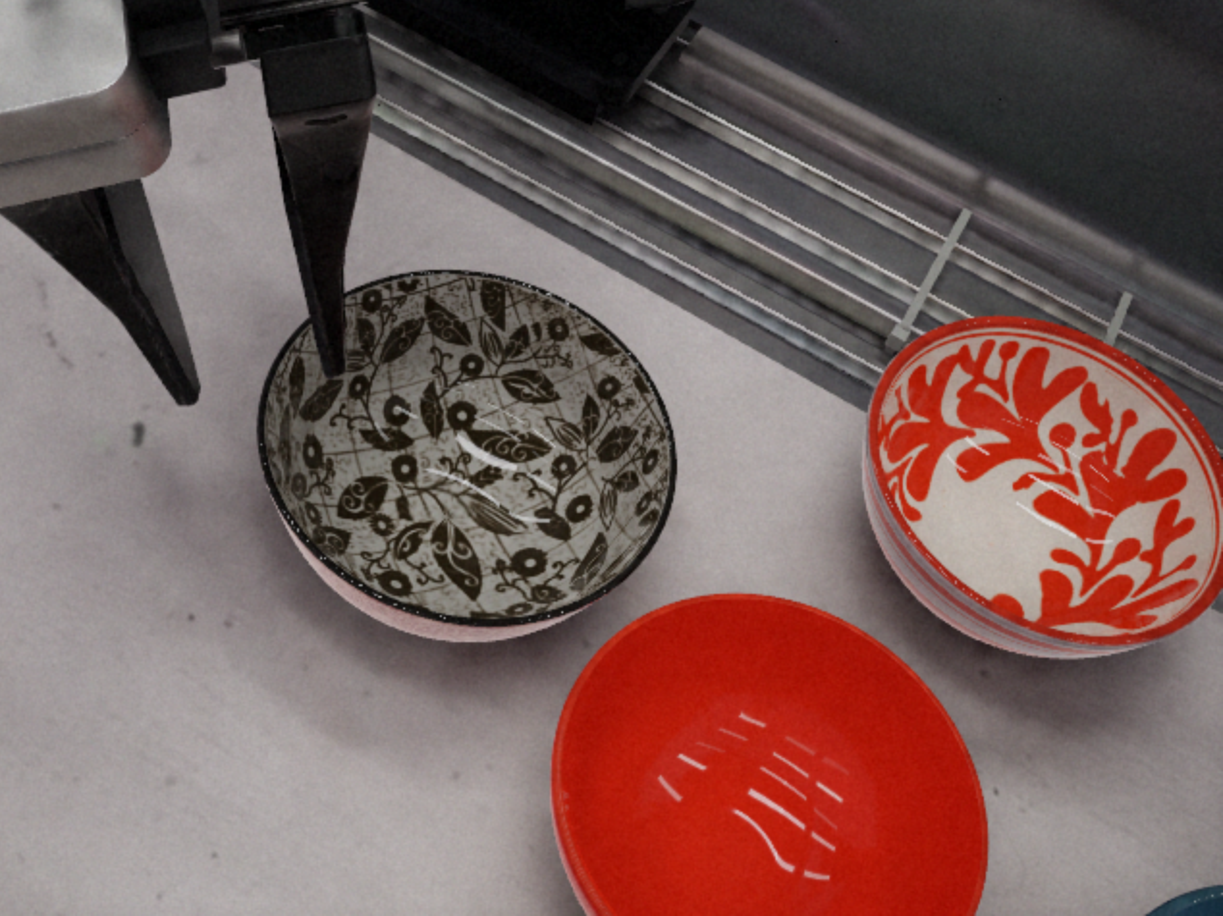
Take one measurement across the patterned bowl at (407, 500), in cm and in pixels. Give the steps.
True size ≈ 11.5 cm
Edge pixels: (357, 287), (575, 613)
Apparent size = √((575 - 357)² + (613 - 287)²) = 392 px
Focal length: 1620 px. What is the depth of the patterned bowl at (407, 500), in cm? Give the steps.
Distance from the camera = focal length × true size / apparent size = 1620 × 11.5 / 392 = 47.5 cm
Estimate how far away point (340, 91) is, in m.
0.30
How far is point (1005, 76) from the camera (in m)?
0.66
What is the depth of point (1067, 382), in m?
0.52
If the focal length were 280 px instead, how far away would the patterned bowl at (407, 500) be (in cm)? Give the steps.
Distance from the camera = focal length × true size / apparent size = 280 × 11.5 / 392 = 8.2 cm
